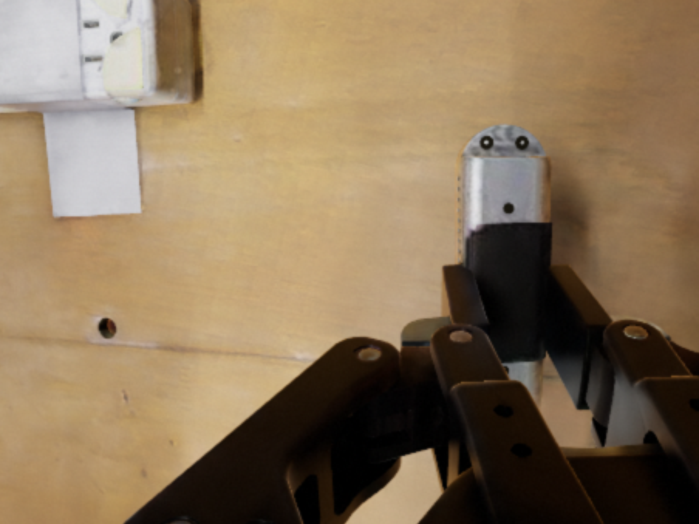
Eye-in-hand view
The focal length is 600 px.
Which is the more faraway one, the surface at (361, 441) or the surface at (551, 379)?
The surface at (551, 379)
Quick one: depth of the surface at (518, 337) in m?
0.15 meters
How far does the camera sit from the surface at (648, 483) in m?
0.08 meters
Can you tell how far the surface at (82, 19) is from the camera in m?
0.24 meters
